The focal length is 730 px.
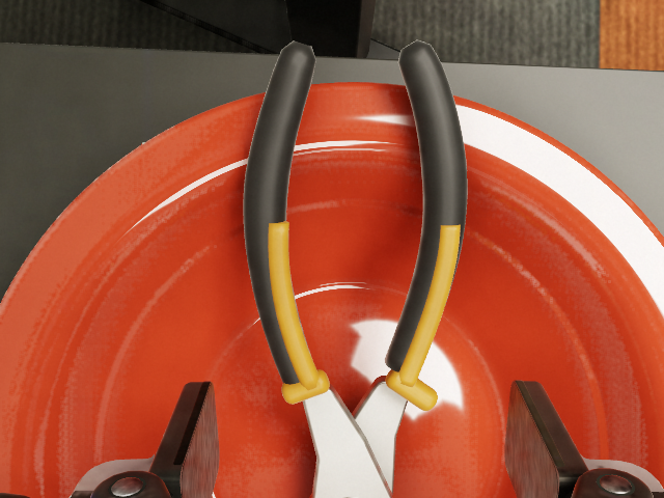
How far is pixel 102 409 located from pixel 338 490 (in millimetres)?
64

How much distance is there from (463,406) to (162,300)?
92 mm

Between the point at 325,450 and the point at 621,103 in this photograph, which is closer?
the point at 325,450

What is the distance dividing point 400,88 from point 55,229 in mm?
88

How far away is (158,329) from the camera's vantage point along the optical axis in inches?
7.58

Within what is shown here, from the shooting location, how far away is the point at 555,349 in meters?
0.192

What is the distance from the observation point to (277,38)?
947mm

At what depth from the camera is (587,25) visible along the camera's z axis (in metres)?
0.982

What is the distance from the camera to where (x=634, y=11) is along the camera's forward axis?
985 millimetres

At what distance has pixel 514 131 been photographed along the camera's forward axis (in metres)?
0.173

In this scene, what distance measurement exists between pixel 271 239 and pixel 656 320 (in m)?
0.091

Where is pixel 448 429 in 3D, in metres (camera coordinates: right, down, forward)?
(0.034, 0.052, 0.213)

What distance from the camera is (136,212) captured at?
171 mm

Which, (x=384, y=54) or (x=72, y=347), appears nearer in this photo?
(x=72, y=347)

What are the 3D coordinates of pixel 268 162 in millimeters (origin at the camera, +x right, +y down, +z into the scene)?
(-14, -19, 163)

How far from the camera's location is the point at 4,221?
0.221m
